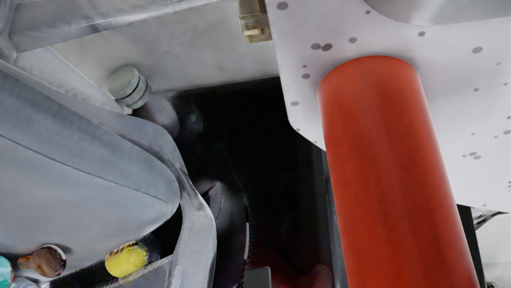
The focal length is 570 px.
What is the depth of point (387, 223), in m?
0.152
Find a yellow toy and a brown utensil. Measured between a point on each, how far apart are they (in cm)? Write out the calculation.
Yellow toy: pixel (123, 266), depth ≈ 64.0 cm
Brown utensil: pixel (47, 262), depth ≈ 60.7 cm
Gap across the image ≈ 7.3 cm
Depth gap = 64.0 − 60.7 = 3.3 cm
Distance = √(gap across the image² + depth gap²) = √(7.3² + 3.3²) = 8.0 cm
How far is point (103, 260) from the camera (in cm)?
71.2
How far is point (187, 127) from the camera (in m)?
1.028
